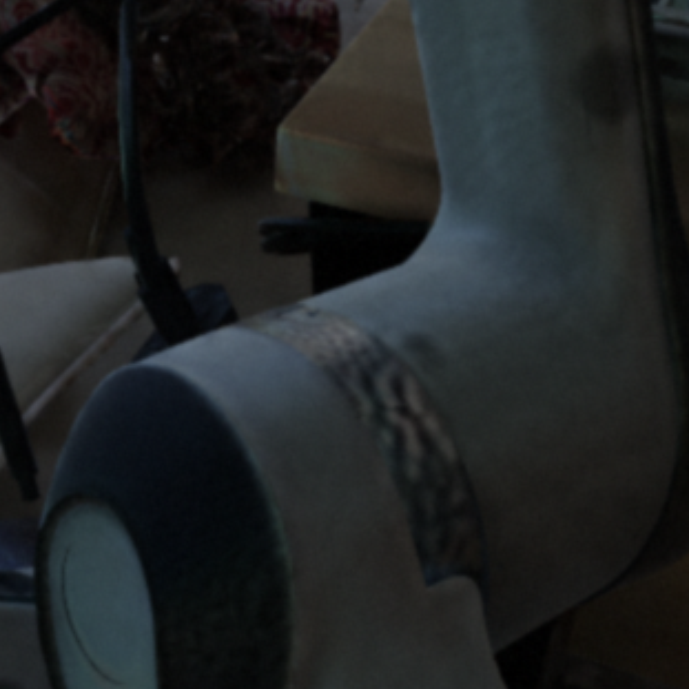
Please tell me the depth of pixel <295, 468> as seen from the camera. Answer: 0.309 m.
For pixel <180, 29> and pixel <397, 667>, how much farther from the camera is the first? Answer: 0.676 m.
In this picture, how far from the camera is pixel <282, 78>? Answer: 1.025 m.
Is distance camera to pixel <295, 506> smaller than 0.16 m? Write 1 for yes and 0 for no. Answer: 0
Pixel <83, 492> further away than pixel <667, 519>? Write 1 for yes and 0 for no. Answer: 0
